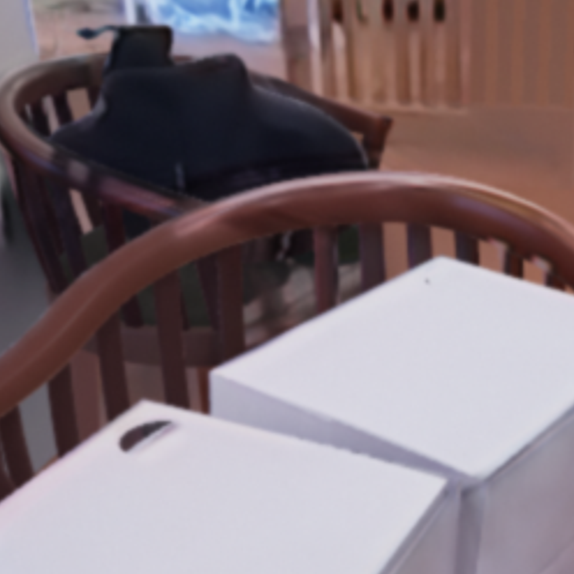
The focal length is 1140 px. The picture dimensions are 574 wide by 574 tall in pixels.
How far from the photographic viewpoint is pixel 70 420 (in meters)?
1.211

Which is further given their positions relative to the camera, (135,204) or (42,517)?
(135,204)

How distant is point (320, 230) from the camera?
52.16 inches

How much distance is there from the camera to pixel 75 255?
1.716 meters

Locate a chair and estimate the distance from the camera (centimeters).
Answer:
(376, 195), 129.4 centimeters

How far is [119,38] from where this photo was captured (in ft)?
5.845

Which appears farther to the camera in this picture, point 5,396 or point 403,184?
point 403,184

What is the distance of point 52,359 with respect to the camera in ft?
3.753

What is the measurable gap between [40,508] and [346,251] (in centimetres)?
153.0

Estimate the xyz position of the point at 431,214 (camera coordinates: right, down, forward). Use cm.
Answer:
(16.2, -8.1, 127.7)

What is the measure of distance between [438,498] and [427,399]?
0.206 ft

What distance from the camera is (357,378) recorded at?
430 millimetres

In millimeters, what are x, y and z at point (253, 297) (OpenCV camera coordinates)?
(-49, 16, 1714)

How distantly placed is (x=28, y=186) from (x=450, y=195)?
0.737 metres

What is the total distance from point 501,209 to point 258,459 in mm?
874

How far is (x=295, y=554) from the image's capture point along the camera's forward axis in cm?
32.8

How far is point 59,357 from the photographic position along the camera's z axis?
1.152 m

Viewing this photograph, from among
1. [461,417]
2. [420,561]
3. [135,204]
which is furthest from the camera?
[135,204]
